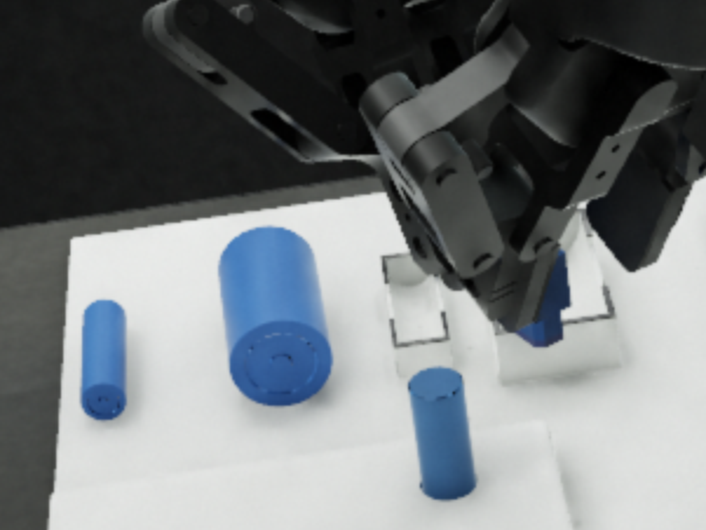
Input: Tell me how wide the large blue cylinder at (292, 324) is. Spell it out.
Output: three centimetres
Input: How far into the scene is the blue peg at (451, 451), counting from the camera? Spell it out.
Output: sixty-nine centimetres
